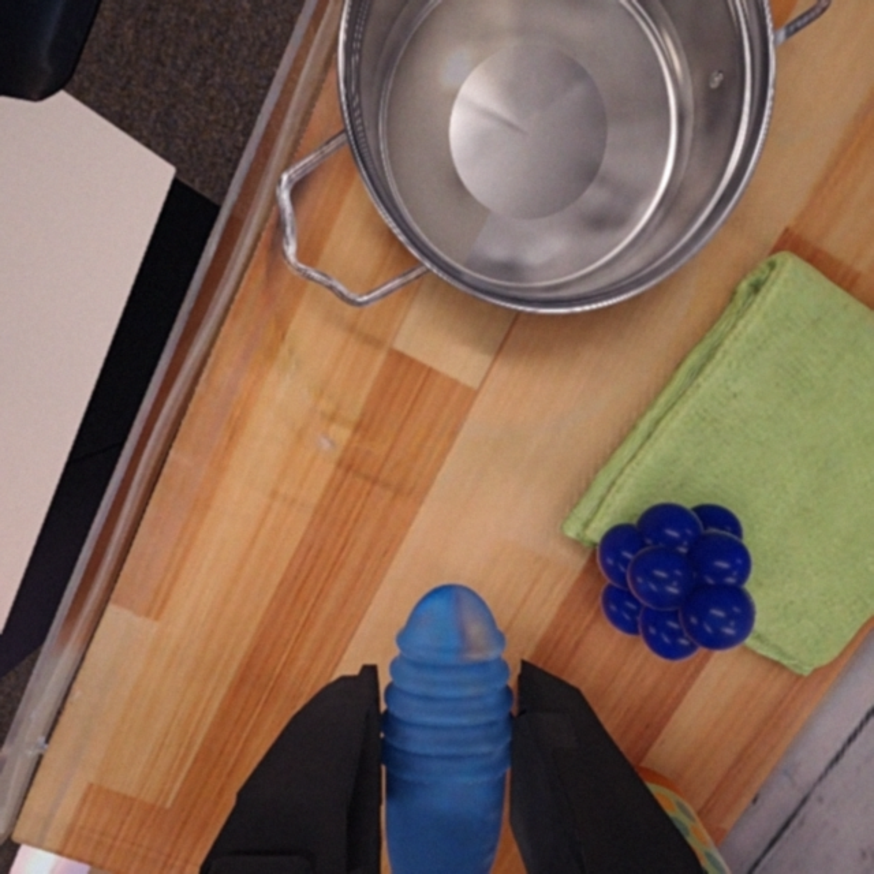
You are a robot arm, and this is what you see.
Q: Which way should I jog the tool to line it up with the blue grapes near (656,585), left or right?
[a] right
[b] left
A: a
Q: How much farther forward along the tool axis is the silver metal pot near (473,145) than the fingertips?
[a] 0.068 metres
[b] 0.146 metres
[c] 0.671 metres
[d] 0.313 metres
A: a
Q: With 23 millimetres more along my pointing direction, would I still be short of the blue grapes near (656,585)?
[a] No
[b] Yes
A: b
